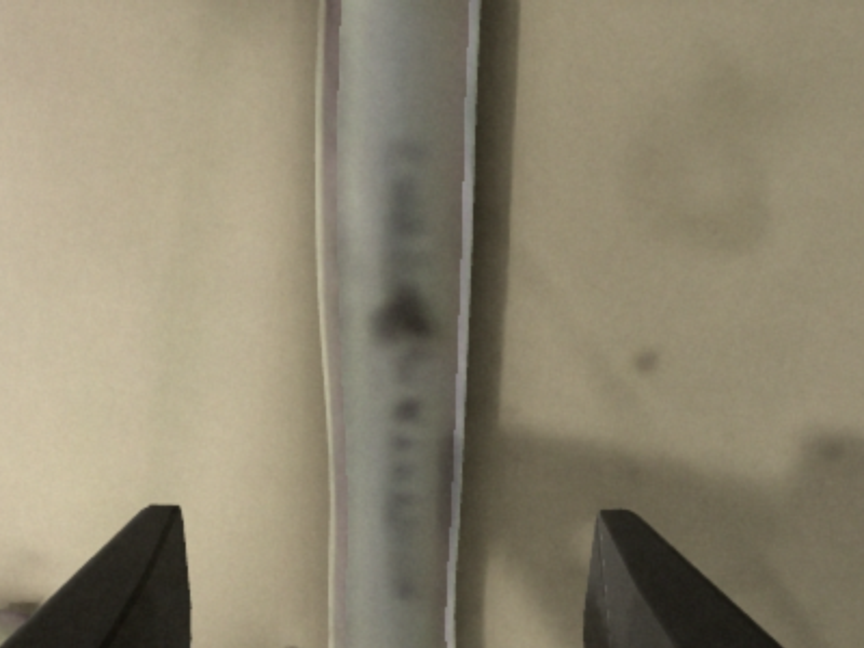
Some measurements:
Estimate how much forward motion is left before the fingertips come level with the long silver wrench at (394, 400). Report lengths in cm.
About 3.9 centimeters, forward only.
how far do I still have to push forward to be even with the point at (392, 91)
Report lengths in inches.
Close to 1.5 inches.
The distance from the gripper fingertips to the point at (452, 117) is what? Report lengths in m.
I estimate 0.046 meters.
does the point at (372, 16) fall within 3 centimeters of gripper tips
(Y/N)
N.
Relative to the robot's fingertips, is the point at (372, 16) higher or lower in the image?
The point at (372, 16) is higher in the image.
